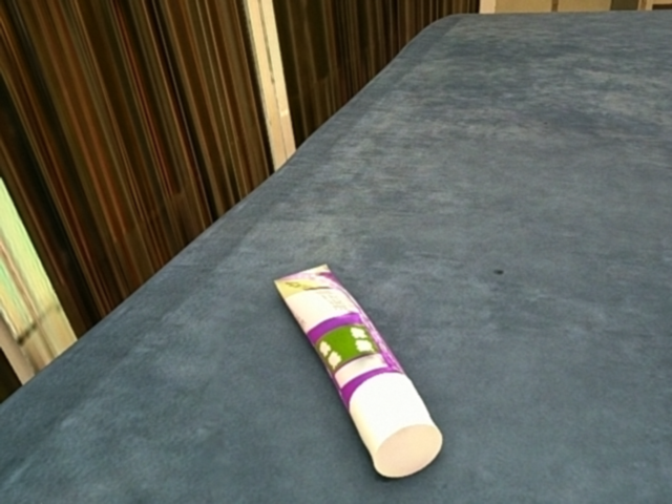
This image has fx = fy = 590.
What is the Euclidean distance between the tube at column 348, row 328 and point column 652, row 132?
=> 15.0 inches
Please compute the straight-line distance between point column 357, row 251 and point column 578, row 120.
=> 11.4 inches
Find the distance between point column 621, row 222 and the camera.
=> 16.3 inches
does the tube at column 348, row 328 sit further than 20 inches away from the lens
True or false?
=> false
